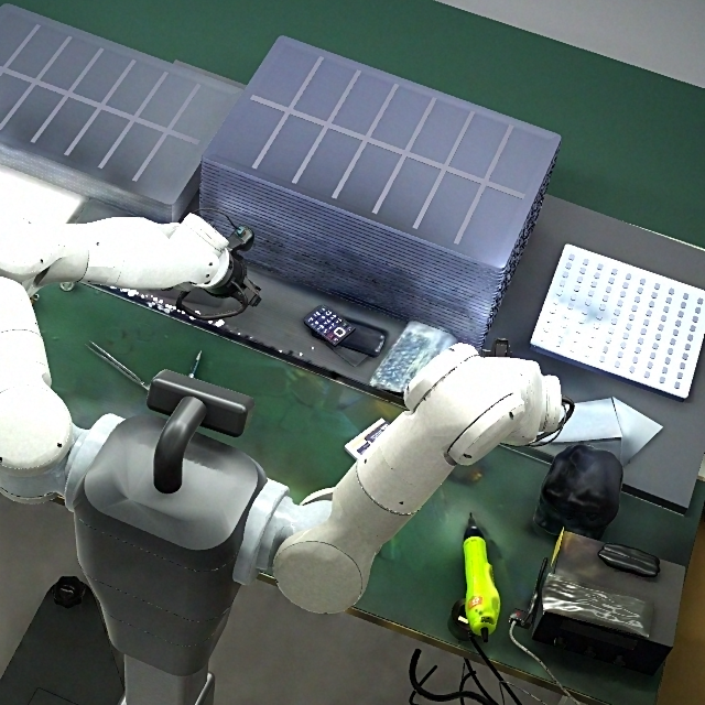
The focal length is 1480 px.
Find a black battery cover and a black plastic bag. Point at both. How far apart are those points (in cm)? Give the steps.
Black battery cover: pixel (370, 339), depth ≈ 246.4 cm
Black plastic bag: pixel (584, 483), depth ≈ 226.4 cm
Gap in the image plane ≈ 39.3 cm
Depth gap = 246.4 − 226.4 = 20.0 cm
Distance = √(gap in the image plane² + depth gap²) = √(39.3² + 20.0²) = 44.1 cm
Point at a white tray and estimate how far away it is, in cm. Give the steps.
Position in the image: (579, 347)
Edges: (547, 294), (700, 346)
Size in the image = √((700 − 547)² + (346 − 294)²) = 162 px
Actual size ≈ 27.4 cm
Distance = focal length × actual size / size in the image = 1480 × 27.4 / 162 = 250.3 cm
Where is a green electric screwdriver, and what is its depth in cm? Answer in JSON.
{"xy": [477, 578], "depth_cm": 217.8}
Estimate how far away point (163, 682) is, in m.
2.124
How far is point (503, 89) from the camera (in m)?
2.897
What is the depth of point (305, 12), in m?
2.964
